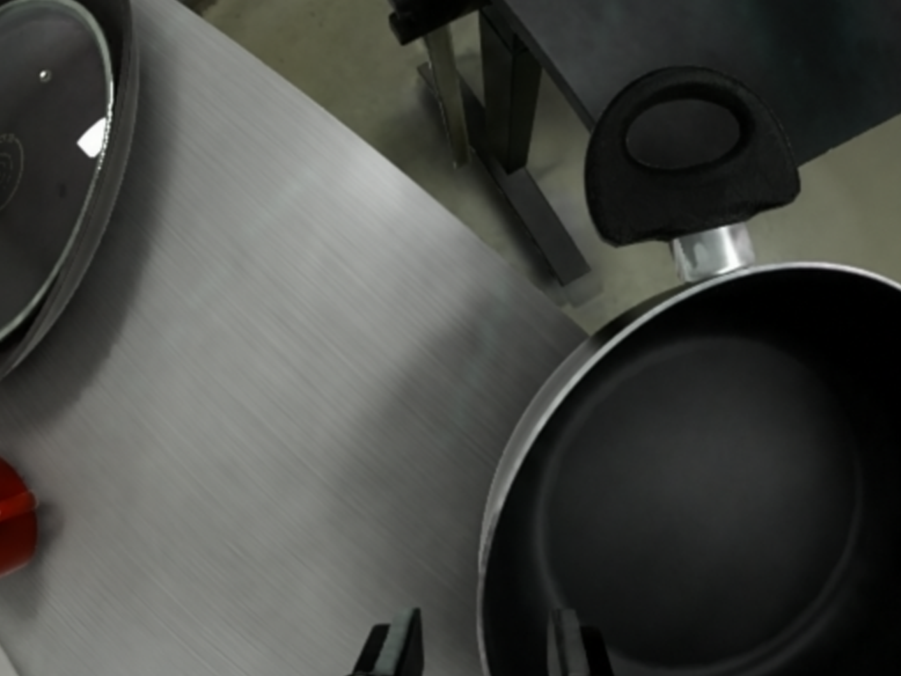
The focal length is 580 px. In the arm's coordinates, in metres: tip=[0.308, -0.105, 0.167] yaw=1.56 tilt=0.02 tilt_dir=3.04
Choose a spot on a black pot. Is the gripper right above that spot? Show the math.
Black pot: at (785, 530)
Going straight down, the gripper lands at: (489, 538)
Gap right in the picture ~ 0.162 m
Gap up in the picture ~ -0.016 m
Picture right, in the arm's axes = (cos(yaw), sin(yaw)) = (cos(1.56), sin(1.56)) = (0.011, 1.000)
Picture up, in the arm's axes = (-sin(yaw), cos(yaw)) = (-1.000, 0.011)
Move = gap right * picture right + gap up * picture up = 0.162 * (0.011, 1.000) + (-0.016) * (-1.000, 0.011) = (0.018, 0.162) m
Goal = tip + move = (0.308, -0.105) + (0.018, 0.162) = (0.326, 0.057) m
Distance to move = sqrt(0.018**2 + 0.162**2) = 0.163 m
Lined up (within 0.02 m)? 0.163 >= 0.02, so no
